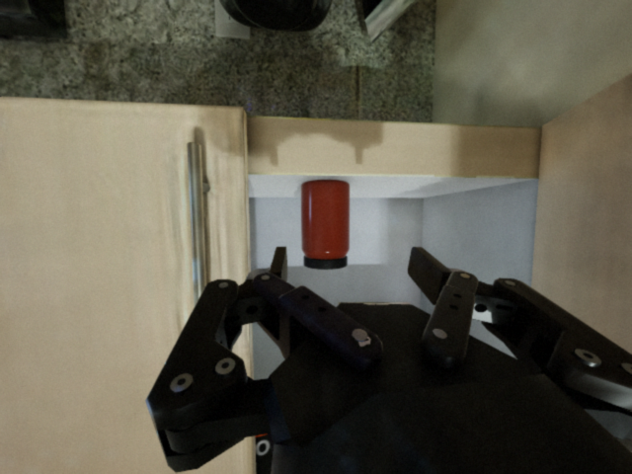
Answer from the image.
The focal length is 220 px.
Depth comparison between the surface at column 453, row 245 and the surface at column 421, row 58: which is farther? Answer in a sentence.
Of the pair the surface at column 453, row 245 and the surface at column 421, row 58, the one farther out is the surface at column 421, row 58.
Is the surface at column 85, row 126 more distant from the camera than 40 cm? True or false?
False.
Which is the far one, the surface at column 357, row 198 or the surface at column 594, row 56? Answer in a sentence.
Comparing how far the surface at column 357, row 198 and the surface at column 594, row 56 are from the camera, the farther is the surface at column 357, row 198.
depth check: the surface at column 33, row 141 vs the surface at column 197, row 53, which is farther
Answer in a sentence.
Measured from the camera, the farther of the surface at column 33, row 141 and the surface at column 197, row 53 is the surface at column 197, row 53.
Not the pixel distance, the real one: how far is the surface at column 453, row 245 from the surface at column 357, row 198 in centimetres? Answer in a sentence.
Taking depth into account, the surface at column 453, row 245 and the surface at column 357, row 198 are 23.4 cm apart.
